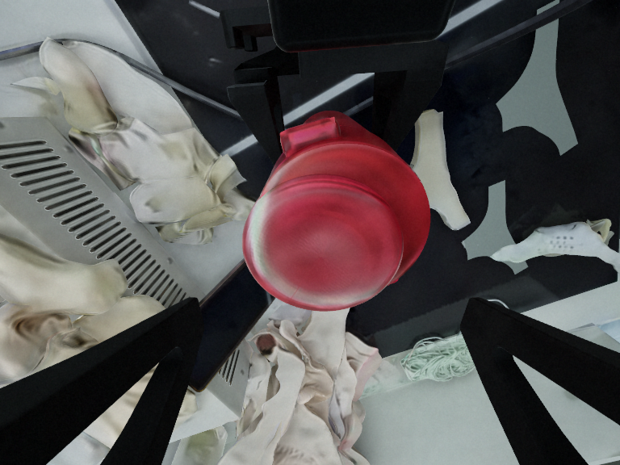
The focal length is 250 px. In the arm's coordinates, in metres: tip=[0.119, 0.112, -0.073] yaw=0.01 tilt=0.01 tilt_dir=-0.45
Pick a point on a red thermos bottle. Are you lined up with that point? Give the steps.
Red thermos bottle: pixel (343, 186)
Spot straight below the gripper: (329, 282)
Gap right in the picture ≈ 0.003 m
Gap up in the picture ≈ 0.039 m
Picture right, in the arm's axes = (cos(yaw), sin(yaw)) = (cos(0.01), sin(0.01)) = (1.000, 0.010)
Picture up, in the arm's axes = (-sin(yaw), cos(yaw)) = (-0.010, 1.000)
Move = gap right × picture right + gap up × picture up = 0.003 × (1.000, 0.010) + 0.039 × (-0.010, 1.000) = (0.003, 0.039) m
Target = tip + move = (0.119, 0.112) + (0.003, 0.039) = (0.122, 0.151) m
Distance to move = √(0.003² + 0.039²) = 0.039 m
Lined up (within 0.02 m)? 0.039 ≥ 0.02, so no
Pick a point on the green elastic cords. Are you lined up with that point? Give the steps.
Green elastic cords: pixel (437, 358)
Spot straight below the gripper: (329, 282)
Gap right in the picture ≈ 0.209 m
Gap up in the picture ≈ -0.313 m
Picture right, in the arm's axes = (cos(yaw), sin(yaw)) = (cos(0.01), sin(0.01)) = (1.000, 0.010)
Picture up, in the arm's axes = (-sin(yaw), cos(yaw)) = (-0.010, 1.000)
Move = gap right × picture right + gap up × picture up = 0.209 × (1.000, 0.010) + (-0.313) × (-0.010, 1.000) = (0.212, -0.311) m
Target = tip + move = (0.119, 0.112) + (0.212, -0.311) = (0.331, -0.199) m
Distance to move = √(0.212² + (-0.311)²) = 0.376 m
Lined up (within 0.02 m)? 0.376 ≥ 0.02, so no
